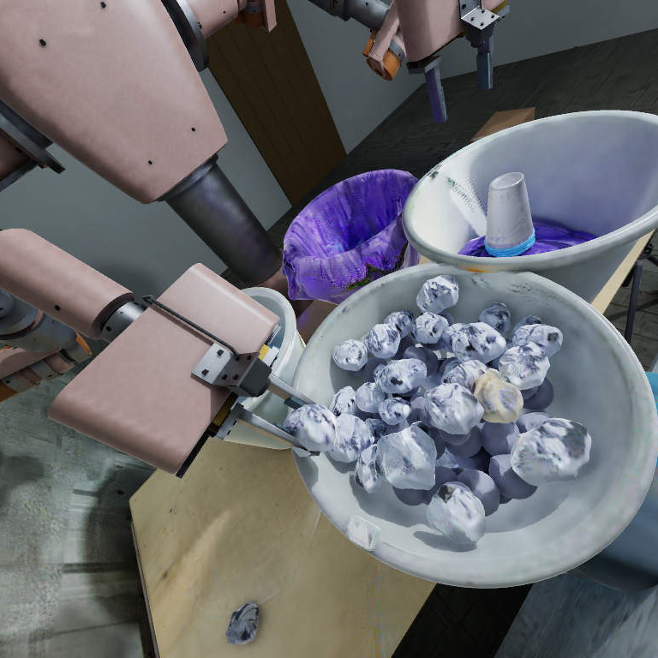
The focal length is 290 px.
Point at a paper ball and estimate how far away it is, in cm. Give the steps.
Location: (314, 419)
Opposite edges: (305, 404), (318, 450)
Apparent span = sqrt((318 - 305)**2 + (450 - 404)**2) = 48 px
Real span ~ 3.8 cm
Distance from the camera = focal length * real span / apparent span = 290 * 3.8 / 48 = 23.0 cm
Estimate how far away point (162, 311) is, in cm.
21.2
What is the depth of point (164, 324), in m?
0.209
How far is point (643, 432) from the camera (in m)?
0.191
